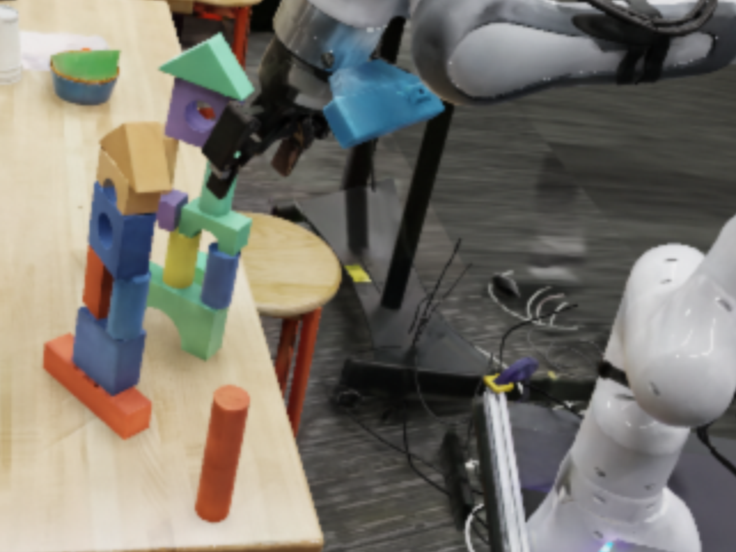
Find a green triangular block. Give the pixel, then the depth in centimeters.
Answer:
(218,60), 116.0 centimeters

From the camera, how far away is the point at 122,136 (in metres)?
1.046

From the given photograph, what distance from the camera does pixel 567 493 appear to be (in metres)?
1.254

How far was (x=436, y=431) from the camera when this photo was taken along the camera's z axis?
9.252 ft

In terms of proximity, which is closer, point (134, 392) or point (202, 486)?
point (202, 486)

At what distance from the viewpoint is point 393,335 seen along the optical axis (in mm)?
2856

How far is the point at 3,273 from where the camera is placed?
1.383 meters

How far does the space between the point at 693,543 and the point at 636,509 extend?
0.109 meters

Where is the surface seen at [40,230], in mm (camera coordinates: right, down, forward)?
(-455, -64, 1482)

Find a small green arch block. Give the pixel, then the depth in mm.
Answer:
[193, 223], 1258 mm

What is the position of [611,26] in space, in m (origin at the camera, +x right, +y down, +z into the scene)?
(0.178, -0.183, 0.789)

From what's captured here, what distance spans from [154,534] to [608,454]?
0.493 meters

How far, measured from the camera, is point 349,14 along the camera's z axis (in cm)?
84.9

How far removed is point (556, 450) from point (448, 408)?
1.410 m

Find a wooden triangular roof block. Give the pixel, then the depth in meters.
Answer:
[145, 140], 1.048 meters

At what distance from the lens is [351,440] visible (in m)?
2.717

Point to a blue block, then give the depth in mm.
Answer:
(97, 356), 1180 mm

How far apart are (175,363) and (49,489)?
0.832 feet

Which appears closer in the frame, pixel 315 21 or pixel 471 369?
pixel 315 21

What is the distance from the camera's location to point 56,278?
1.400 meters

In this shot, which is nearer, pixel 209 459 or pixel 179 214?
pixel 209 459
